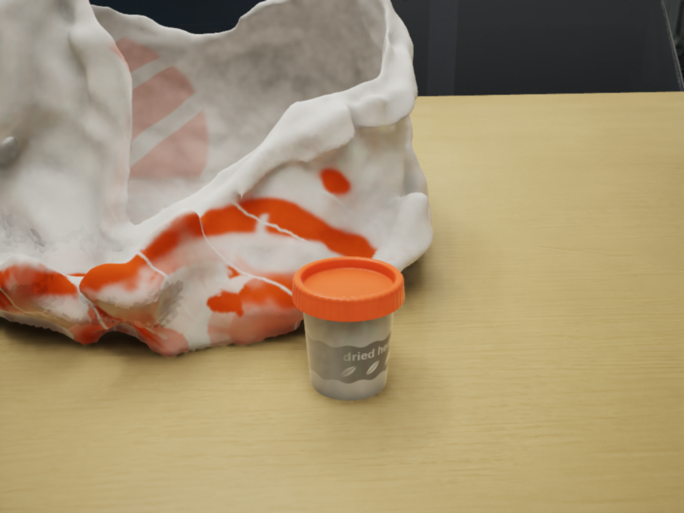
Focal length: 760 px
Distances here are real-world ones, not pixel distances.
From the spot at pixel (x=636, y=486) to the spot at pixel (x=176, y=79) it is 478mm.
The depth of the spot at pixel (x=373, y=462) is 306mm.
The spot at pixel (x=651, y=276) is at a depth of 480mm.
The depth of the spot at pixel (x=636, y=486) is 291mm.
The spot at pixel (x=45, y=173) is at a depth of 432mm.
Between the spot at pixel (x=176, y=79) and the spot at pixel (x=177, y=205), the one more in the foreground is the spot at pixel (x=177, y=205).
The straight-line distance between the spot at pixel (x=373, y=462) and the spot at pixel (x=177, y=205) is 183mm.
